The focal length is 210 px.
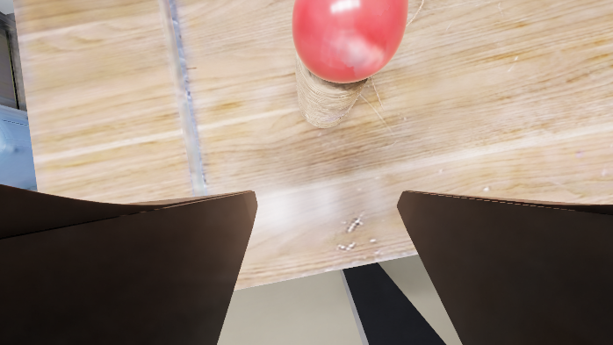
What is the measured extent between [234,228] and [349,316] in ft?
4.218

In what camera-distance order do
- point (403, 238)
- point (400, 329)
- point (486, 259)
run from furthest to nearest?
point (400, 329)
point (403, 238)
point (486, 259)

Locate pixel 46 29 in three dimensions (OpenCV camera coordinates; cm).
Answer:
(-36.1, -19.9, 29.9)

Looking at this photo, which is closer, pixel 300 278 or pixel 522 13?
pixel 522 13

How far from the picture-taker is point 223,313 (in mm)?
71

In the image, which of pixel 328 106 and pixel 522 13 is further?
pixel 522 13

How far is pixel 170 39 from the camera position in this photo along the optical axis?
29.2 centimetres

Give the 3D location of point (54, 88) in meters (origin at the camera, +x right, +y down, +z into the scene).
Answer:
(-0.346, -0.115, 0.294)

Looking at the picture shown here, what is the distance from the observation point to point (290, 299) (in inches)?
43.64

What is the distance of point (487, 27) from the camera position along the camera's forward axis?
27.8cm

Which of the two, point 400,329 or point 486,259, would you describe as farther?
point 400,329

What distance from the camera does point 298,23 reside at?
12.6cm

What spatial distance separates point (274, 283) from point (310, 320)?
27.2 centimetres

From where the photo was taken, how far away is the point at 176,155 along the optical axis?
0.282m

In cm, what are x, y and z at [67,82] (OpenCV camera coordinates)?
(-32.8, -12.4, 29.4)

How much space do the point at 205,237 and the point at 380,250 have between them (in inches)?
10.04

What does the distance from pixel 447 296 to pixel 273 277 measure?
0.769 feet

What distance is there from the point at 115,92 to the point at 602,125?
25.41 inches

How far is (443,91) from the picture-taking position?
10.83 inches

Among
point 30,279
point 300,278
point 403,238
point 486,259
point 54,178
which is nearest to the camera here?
point 30,279

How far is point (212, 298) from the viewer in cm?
6.3

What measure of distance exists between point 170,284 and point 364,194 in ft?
0.816

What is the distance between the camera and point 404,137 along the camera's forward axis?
27.3 cm
